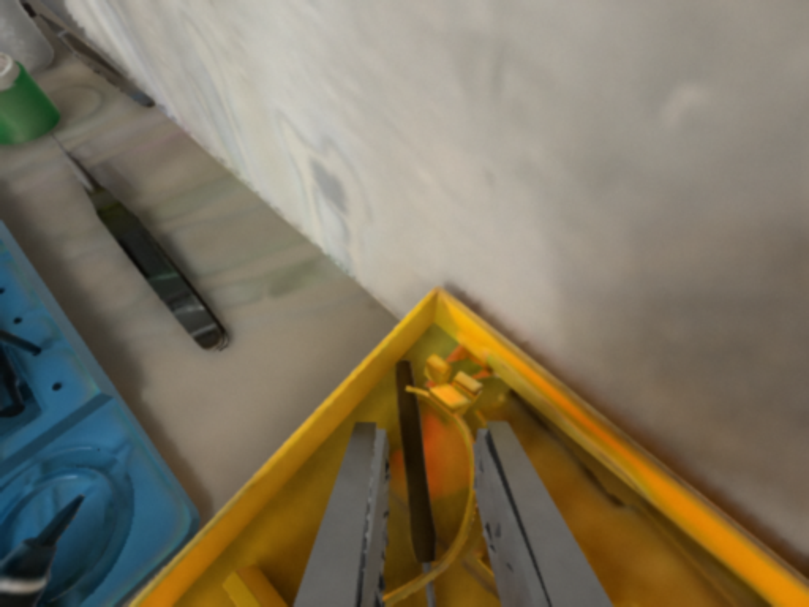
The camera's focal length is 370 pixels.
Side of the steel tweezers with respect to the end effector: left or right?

Left.

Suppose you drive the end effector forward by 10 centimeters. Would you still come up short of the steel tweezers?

Yep.

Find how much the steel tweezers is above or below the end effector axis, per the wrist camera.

12.5 centimeters up.

